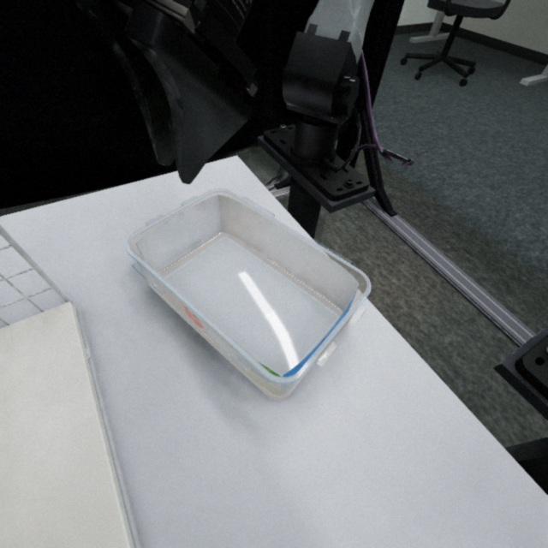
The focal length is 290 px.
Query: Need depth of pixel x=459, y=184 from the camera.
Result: 60.2 inches.
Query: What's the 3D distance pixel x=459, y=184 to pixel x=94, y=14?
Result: 69.4 inches.
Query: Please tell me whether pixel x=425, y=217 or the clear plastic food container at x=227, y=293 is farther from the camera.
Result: Pixel x=425, y=217.
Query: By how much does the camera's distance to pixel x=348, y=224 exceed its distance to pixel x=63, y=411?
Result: 42.6 inches.
